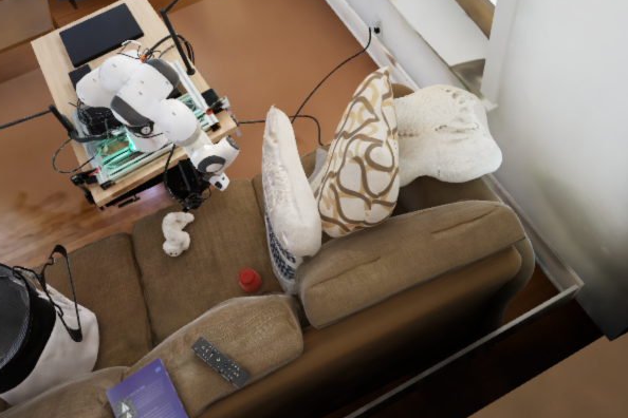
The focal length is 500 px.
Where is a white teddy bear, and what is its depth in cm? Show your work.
Location: (178, 240)
Edges: (171, 256), (180, 212)
Size in the image = sqrt((180 - 171)**2 + (256 - 212)**2) = 45 px
Physical size ~ 17.8 cm
Distance = focal length * physical size / size in the image = 500 * 17.8 / 45 = 197.8 cm
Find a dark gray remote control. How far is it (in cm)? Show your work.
Location: (218, 357)
Edges: (195, 342), (245, 382)
Size in the image = sqrt((245 - 195)**2 + (382 - 342)**2) = 64 px
Physical size ~ 17.9 cm
Distance = focal length * physical size / size in the image = 500 * 17.9 / 64 = 139.8 cm
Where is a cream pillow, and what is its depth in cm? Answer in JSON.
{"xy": [299, 228], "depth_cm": 151.8}
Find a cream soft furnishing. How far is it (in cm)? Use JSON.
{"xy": [440, 132], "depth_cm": 177.4}
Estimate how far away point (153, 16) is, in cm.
250.1
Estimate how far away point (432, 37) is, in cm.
232.2
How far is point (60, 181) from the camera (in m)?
2.925
